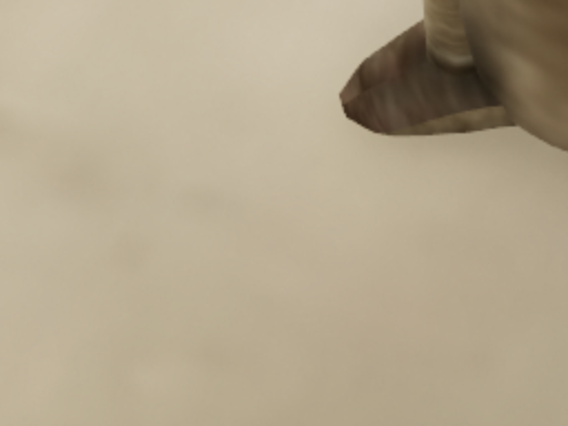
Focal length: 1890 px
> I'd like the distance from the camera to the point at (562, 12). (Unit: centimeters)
20.5 cm
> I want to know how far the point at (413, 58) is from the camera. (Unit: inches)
9.4 in
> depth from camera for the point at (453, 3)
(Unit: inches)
8.8 in
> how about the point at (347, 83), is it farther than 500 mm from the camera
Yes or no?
No
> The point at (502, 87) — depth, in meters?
0.227 m
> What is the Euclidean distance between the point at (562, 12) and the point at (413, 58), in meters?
0.036 m
